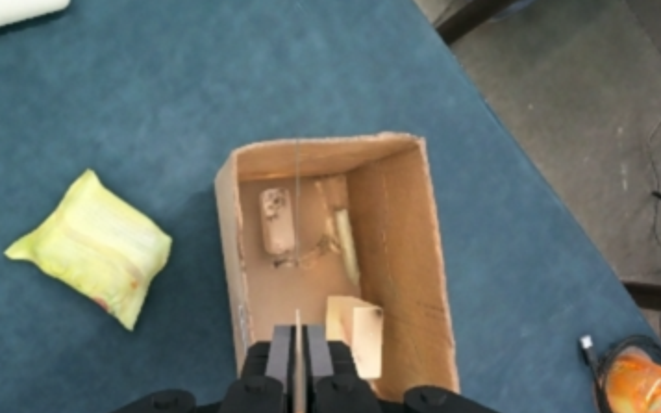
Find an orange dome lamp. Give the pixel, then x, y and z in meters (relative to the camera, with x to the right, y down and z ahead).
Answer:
(650, 386), at (0.330, 0.184, 0.533)

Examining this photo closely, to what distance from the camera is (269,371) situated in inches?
4.65

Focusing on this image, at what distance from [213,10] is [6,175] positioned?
234mm

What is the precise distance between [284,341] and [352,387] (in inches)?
1.30

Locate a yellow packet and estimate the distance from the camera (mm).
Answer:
[128,252], 397 mm

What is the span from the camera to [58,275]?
15.51 inches

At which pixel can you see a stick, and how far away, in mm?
(349, 254), 470 mm

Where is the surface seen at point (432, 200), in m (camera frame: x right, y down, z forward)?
(0.070, -0.004, 0.343)

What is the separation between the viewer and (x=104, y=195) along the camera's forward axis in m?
0.410

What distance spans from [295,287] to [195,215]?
0.115 m

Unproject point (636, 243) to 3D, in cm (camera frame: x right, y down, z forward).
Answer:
(94.2, 11.2, 157.1)

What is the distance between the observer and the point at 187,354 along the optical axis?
439mm

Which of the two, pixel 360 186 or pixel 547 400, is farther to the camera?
pixel 547 400

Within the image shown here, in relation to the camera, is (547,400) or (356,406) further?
(547,400)

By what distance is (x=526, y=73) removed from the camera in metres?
1.474

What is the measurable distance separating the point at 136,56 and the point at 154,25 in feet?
0.114

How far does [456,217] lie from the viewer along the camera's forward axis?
1.728 feet

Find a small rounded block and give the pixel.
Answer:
(274, 202)

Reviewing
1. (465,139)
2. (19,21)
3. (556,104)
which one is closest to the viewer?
(19,21)

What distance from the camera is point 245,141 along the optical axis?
0.461 m

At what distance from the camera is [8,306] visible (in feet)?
1.302
